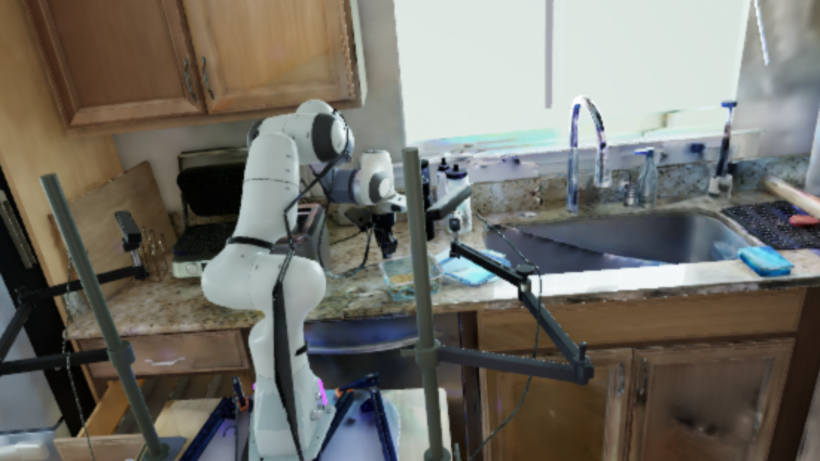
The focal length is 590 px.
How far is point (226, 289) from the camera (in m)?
1.137
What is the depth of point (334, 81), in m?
1.678
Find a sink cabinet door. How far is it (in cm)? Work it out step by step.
Position in the image: (706, 429)
Opposite edges: (626, 414), (775, 427)
Size in the image = √((775 − 626)² + (427 − 414)²) = 150 px
Actual size ≈ 43.4 cm
Distance = focal length × actual size ÷ size in the image = 590 × 43.4 ÷ 150 = 170.7 cm
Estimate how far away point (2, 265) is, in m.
1.519
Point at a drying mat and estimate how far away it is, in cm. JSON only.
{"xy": [770, 219], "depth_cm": 181.0}
